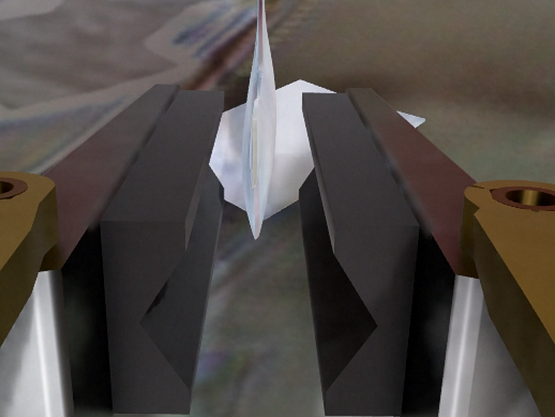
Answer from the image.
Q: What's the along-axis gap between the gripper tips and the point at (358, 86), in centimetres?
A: 3.0
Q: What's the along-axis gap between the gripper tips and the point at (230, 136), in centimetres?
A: 2.1
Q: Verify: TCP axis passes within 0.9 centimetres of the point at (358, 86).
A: no
